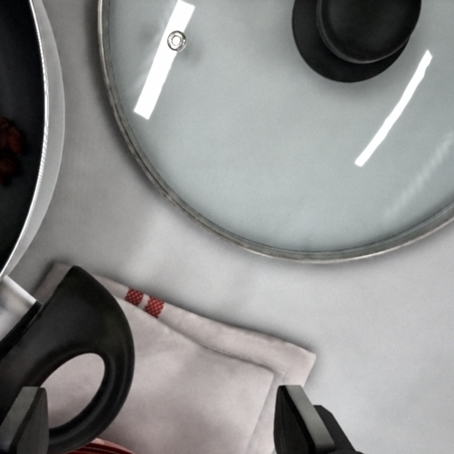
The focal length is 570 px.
Query: Say the move that gets the fingers lined up with point (162, 189). Measure in inches.
Result: right: 0.1, up: 2.0
Query: How far left or right should I steer the arm to line up with point (327, 322) (inches)?
Result: right: 4.1
Query: 4 inches forward along the gripper axis — would that still leave it short of point (327, 322)? True or false?
Result: true
Query: How far ahead of the fingertips is point (162, 189), measured along the gripper's pointing direction (inches)? Number only.
Result: 5.8
